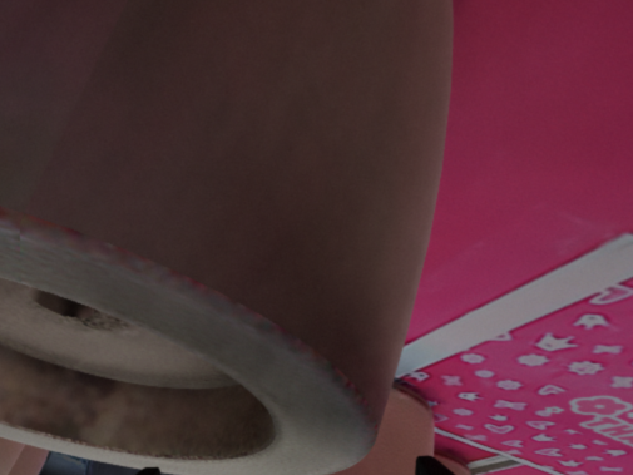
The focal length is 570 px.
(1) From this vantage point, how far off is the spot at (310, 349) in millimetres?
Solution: 70 mm
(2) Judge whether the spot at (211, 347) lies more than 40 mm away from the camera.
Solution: yep
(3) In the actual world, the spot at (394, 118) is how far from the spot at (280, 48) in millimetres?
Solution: 24 mm
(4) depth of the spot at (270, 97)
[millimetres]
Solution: 73 mm
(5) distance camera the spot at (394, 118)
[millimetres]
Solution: 91 mm
